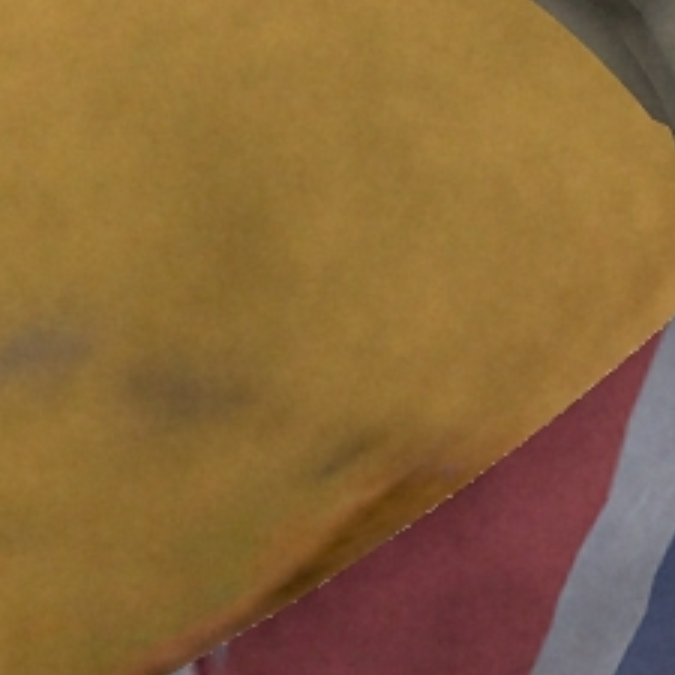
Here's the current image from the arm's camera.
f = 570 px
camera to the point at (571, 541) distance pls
0.107 meters
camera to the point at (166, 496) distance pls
0.057 meters
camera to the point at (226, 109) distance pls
0.052 meters
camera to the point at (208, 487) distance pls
0.058 meters
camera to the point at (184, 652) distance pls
0.061 meters
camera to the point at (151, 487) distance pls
0.056 meters
